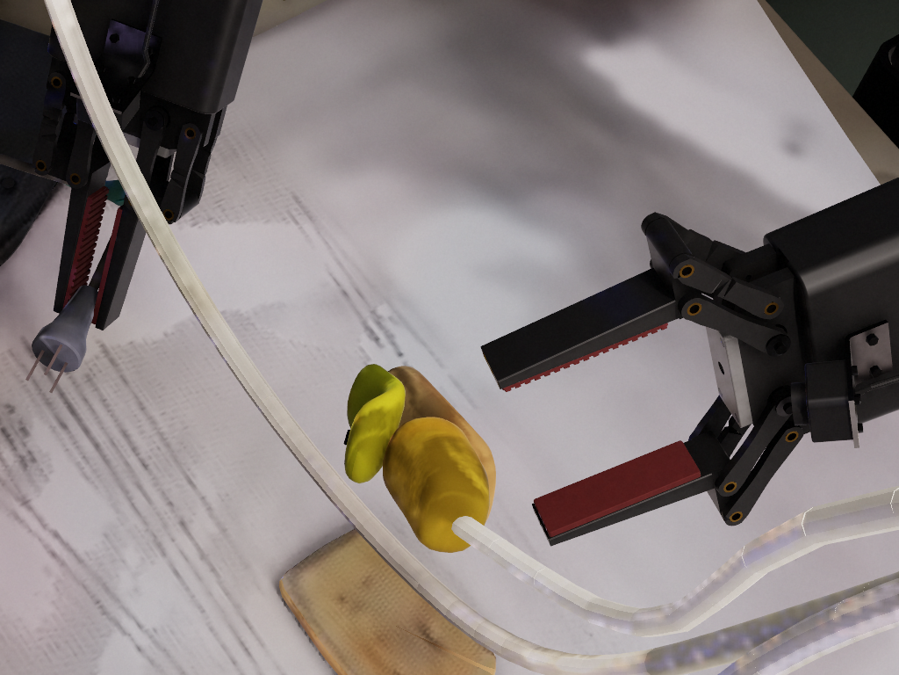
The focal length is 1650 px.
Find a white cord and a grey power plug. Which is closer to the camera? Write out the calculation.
White cord: pixel (807, 531), depth ≈ 37.6 cm
Grey power plug: pixel (62, 334), depth ≈ 85.8 cm
Compare the depths: 37.6 < 85.8
Closer to the camera: white cord
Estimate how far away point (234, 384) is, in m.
1.084
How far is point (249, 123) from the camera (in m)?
1.190
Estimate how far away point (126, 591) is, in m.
1.005
